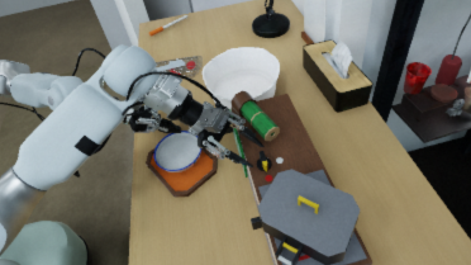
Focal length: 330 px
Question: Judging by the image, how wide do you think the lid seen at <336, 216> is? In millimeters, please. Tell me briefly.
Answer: The lid seen at <336, 216> measures 152 millimetres across.

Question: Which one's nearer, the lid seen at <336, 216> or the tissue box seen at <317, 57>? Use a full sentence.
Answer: Of the lid seen at <336, 216> and the tissue box seen at <317, 57>, the camera is closer to the lid.

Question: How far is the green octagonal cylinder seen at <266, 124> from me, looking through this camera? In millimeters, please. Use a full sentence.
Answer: Measured from the camera, the green octagonal cylinder seen at <266, 124> is 727 millimetres away.

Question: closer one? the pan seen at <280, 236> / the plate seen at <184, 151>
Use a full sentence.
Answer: Out of the pan seen at <280, 236> and the plate seen at <184, 151>, closest to the camera is the pan.

